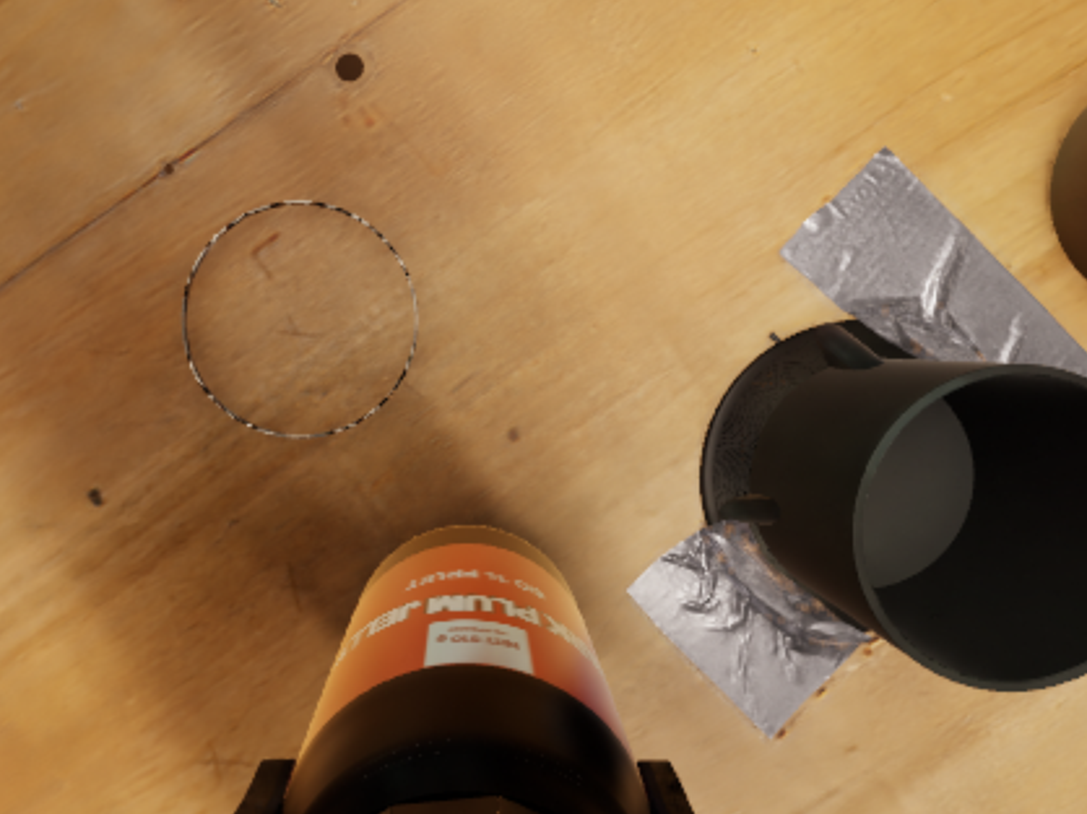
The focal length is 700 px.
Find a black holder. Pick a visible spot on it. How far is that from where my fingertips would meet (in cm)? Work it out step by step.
Where the fingertips would meet: at (465, 777), depth ≈ 15.2 cm
Black holder: at (841, 518), depth ≈ 17.2 cm
Ahead = object depth − fingertip depth = 17.2 − 15.2 = 2.0 cm
Right of the fingertips ≈ 9.3 cm
Down from the fingertips ≈ -5.3 cm
Distance = √(ahead² + right² + down²) = √(2.0² + 9.3² + (-5.3)²) = 10.9 cm
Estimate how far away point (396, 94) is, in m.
0.23
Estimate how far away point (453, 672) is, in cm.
12.7
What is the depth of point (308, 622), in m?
0.24
